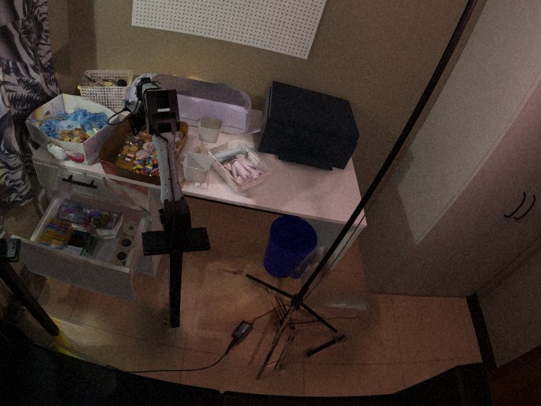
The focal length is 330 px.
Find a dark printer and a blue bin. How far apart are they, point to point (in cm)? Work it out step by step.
Dark printer: pixel (322, 136), depth ≈ 134.2 cm
Blue bin: pixel (281, 254), depth ≈ 165.4 cm
Offset across the image ≈ 58.2 cm
Depth offset = 165.4 - 134.2 = 31.2 cm
Distance = sqrt(offset across the image^2 + depth offset^2) = sqrt(58.2^2 + 31.2^2) = 66.0 cm
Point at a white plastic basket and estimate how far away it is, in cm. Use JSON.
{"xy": [127, 90], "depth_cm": 131.3}
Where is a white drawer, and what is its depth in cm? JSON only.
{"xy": [101, 191], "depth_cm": 117.6}
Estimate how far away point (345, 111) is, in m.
1.475
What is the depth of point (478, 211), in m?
1.323
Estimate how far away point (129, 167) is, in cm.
116.1
